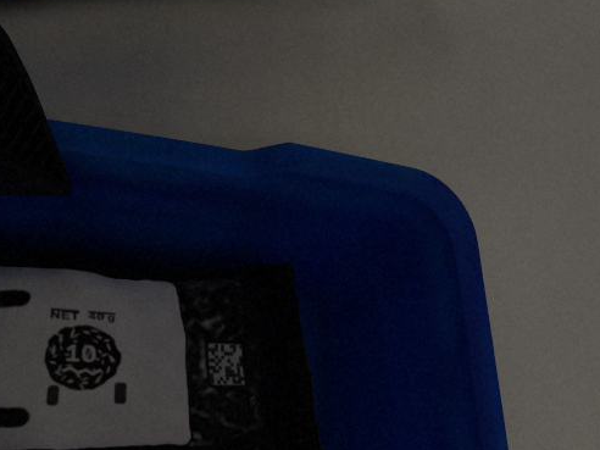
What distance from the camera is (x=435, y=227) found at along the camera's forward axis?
27.3 cm

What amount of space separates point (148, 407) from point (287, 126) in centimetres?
15.5

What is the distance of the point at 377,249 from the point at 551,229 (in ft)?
0.490

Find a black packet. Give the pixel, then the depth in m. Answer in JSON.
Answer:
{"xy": [216, 372], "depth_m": 0.263}

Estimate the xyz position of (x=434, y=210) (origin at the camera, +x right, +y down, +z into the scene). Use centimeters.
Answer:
(4.7, -0.5, 27.0)

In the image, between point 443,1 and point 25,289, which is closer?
point 25,289

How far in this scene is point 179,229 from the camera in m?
0.270

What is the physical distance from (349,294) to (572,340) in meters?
0.139

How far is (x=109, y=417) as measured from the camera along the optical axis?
0.798 ft

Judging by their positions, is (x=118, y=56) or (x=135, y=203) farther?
(x=118, y=56)

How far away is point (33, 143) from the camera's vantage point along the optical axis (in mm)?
169

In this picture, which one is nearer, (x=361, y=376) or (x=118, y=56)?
(x=361, y=376)

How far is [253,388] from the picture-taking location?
0.266m

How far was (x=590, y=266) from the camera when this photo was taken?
1.327 feet

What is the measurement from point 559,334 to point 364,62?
166 millimetres

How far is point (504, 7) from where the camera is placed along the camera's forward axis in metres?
0.447

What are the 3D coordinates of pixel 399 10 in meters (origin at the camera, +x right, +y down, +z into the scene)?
(0.053, -0.113, 0.411)

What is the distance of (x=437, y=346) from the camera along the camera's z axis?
26.9 cm
